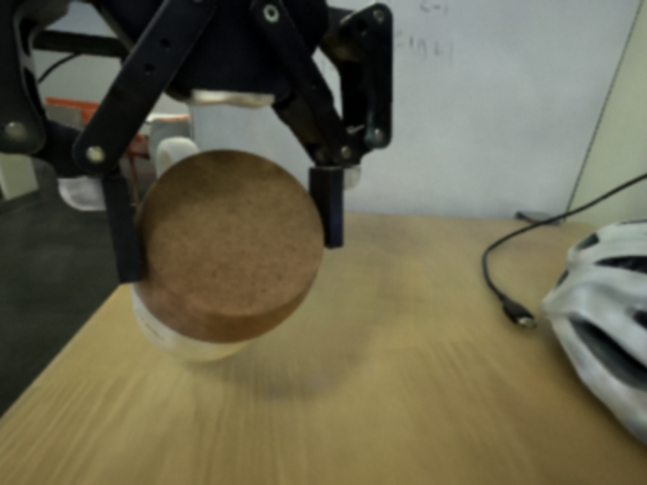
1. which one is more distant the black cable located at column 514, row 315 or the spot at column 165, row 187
black cable located at column 514, row 315
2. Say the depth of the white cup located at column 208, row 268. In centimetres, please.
13.1
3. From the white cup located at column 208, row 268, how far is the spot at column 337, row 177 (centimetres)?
6.7
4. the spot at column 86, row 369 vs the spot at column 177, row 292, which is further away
spot at column 86, row 369
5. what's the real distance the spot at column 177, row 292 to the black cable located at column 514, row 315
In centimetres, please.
29.6
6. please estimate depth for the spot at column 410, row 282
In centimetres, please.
37.9
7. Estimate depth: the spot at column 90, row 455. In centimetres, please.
17.5
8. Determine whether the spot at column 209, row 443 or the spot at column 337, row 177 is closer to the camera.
spot at column 337, row 177
